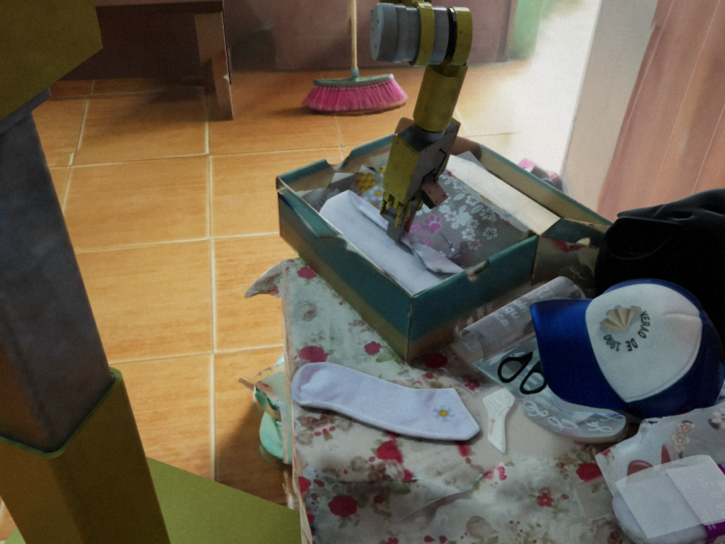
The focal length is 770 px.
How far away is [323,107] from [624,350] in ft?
7.124

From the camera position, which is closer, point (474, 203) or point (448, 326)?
point (448, 326)

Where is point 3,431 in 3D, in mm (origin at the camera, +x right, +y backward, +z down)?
(-414, -890, 184)

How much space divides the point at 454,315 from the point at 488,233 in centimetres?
14.7

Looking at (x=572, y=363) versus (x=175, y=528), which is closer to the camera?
(x=572, y=363)

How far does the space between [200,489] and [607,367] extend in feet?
2.662

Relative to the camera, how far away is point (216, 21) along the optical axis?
2.693 metres

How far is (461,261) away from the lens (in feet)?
3.839

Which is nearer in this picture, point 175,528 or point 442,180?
point 442,180

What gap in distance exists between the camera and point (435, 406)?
102.7 cm

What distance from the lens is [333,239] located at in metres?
1.126

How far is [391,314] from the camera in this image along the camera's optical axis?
1.069 meters

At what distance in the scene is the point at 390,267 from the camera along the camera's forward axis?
45.40 inches

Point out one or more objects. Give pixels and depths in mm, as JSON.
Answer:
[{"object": "white daisy sock", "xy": [369, 399], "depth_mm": 1032}, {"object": "white package", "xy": [674, 498], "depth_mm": 893}, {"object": "pink broom", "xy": [340, 98], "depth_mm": 2977}, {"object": "translucent strip", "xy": [497, 431], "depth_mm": 1006}]

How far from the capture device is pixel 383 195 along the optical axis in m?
1.057

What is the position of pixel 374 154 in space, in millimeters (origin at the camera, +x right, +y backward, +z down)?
(21, -1314, -200)

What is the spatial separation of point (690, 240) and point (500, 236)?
0.264 meters

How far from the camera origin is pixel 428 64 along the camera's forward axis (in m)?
0.897
